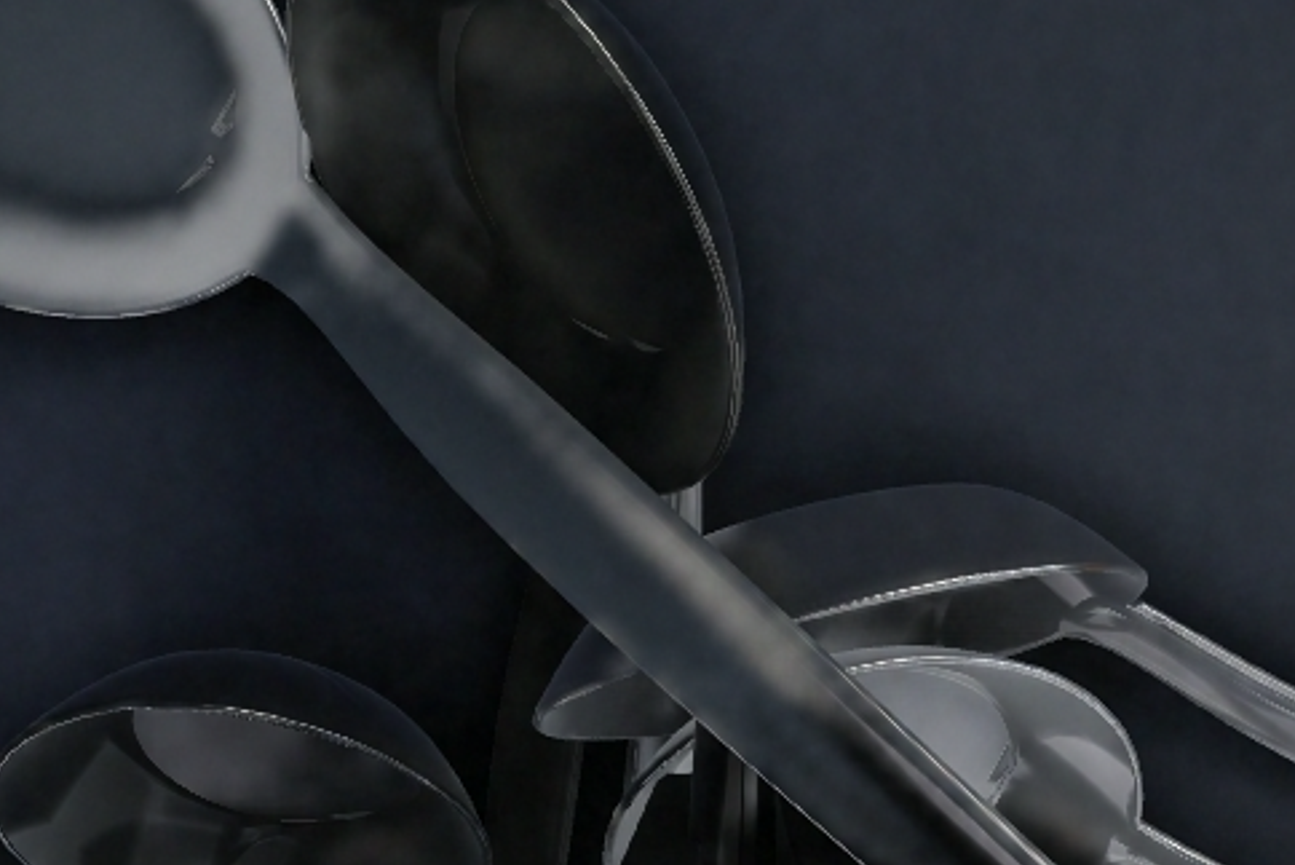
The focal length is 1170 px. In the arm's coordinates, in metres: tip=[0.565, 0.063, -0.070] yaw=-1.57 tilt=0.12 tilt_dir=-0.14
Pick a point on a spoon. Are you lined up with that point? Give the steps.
Spoon: pixel (210, 164)
Where the gripper would land: (722, 731)
Offset right in the picture ≈ -0.049 m
Offset up in the picture ≈ 0.054 m
Picture right, in the arm's axes = (cos(yaw), sin(yaw)) = (cos(-1.57), sin(-1.57)) = (0.001, -1.000)
Picture up, in the arm's axes = (-sin(yaw), cos(yaw)) = (1.000, 0.001)
Move = offset right * picture right + offset up * picture up = -0.049 * (0.001, -1.000) + 0.054 * (1.000, 0.001) = (0.054, 0.049) m
Target = tip + move = (0.565, 0.063) + (0.054, 0.049) = (0.619, 0.112) m
Length of the move = sqrt(0.054^2 + 0.049^2) = 0.073 m
Lined up (within 0.02 m)? 0.073 >= 0.02, so no
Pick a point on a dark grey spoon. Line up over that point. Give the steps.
Dark grey spoon: pixel (250, 783)
Where the gripper would land: (722, 731)
Offset right in the picture ≈ -0.049 m
Offset up in the picture ≈ -0.010 m
Picture right, in the arm's axes = (cos(yaw), sin(yaw)) = (cos(-1.57), sin(-1.57)) = (0.001, -1.000)
Picture up, in the arm's axes = (-sin(yaw), cos(yaw)) = (1.000, 0.001)
Move = offset right * picture right + offset up * picture up = -0.049 * (0.001, -1.000) + (-0.010) * (1.000, 0.001) = (-0.010, 0.049) m
Target = tip + move = (0.565, 0.063) + (-0.010, 0.049) = (0.555, 0.112) m
Length of the move = sqrt((-0.010)^2 + 0.049^2) = 0.050 m
Lined up already (within 0.02 m)? 0.050 >= 0.02, so no
